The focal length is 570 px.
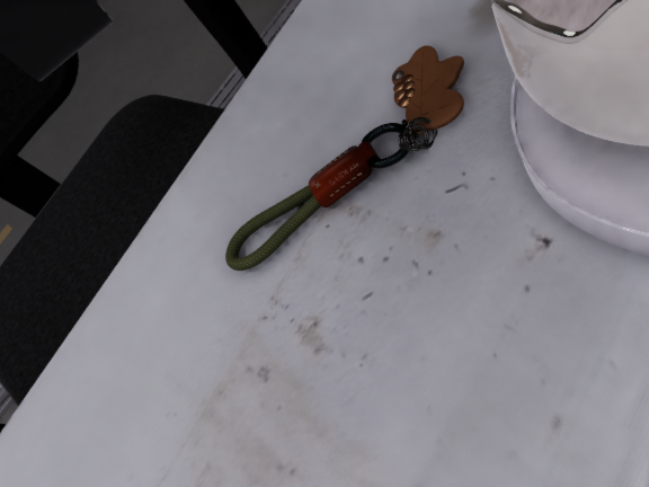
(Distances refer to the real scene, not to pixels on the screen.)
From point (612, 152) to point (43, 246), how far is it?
817 millimetres

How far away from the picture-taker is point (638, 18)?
0.488 feet

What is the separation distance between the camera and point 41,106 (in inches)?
34.85

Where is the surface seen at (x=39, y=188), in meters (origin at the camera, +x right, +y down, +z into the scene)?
(-0.470, -0.090, 0.954)

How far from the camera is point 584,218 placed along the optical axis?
0.221 metres

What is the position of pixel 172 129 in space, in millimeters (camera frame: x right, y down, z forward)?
(-217, -164, 824)

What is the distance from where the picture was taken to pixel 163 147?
2.666 ft

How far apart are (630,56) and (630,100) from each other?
0.017m

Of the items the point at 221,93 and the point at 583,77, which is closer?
the point at 583,77

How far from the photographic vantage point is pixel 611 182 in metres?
0.222

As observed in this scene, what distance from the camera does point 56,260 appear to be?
80.9 cm

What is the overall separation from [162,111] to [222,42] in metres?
0.237

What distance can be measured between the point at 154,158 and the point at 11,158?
25.3 centimetres

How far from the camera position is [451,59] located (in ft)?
1.027

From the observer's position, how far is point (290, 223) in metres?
0.311

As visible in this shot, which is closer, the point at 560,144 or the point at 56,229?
the point at 560,144

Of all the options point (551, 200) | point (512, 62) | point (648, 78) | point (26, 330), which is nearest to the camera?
point (648, 78)

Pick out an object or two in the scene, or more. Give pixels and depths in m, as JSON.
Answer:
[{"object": "keychain", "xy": [427, 91], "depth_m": 0.310}]
